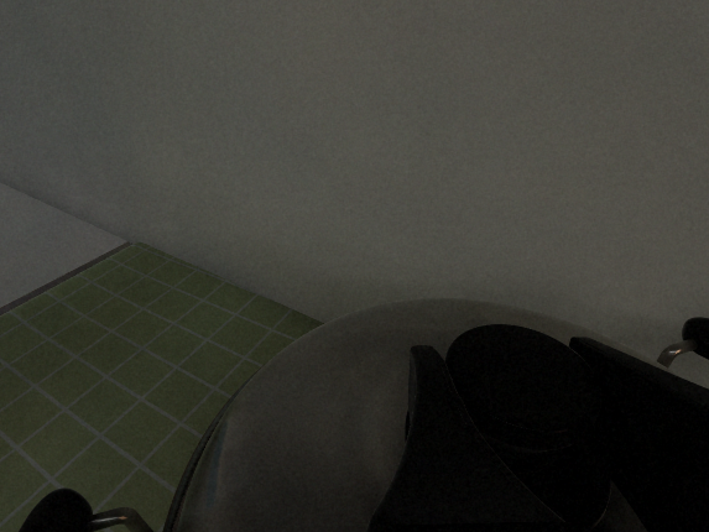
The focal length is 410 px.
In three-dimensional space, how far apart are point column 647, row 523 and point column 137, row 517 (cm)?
14.7 cm
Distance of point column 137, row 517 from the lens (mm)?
138 mm
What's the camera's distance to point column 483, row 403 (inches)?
3.9 in
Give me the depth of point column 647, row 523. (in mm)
96 mm
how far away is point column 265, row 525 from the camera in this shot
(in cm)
11.1 cm
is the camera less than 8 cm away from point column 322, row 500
no
